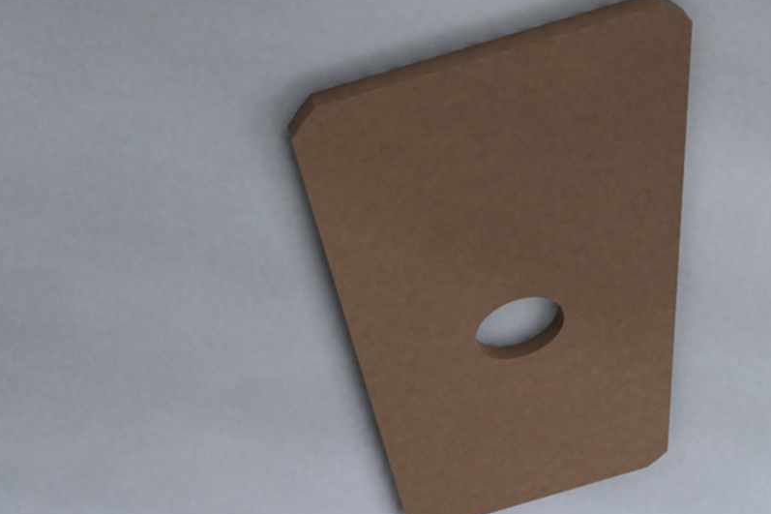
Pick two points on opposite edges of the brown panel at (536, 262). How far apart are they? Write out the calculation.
Physical size ≈ 9.2 cm
Opposite edges: (346, 319), (680, 220)
Apparent size = √((680 − 346)² + (319 − 220)²) = 348 px
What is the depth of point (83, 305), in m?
0.277
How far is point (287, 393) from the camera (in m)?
0.321
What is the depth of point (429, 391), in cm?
32.5
